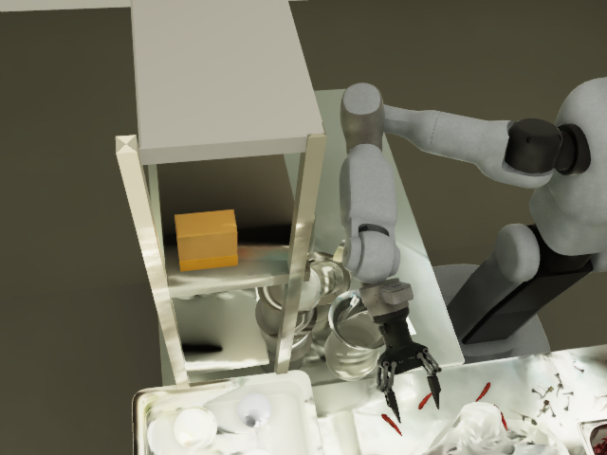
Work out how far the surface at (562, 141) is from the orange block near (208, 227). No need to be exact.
0.7 m.
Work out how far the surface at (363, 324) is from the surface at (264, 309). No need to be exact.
0.3 m.
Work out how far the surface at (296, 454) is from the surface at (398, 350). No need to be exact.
0.4 m.
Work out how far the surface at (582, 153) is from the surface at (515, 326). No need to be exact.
0.9 m.
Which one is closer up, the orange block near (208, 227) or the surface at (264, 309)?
The orange block near (208, 227).
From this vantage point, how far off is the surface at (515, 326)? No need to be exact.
2.0 m.
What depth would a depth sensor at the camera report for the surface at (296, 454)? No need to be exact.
1.4 m.
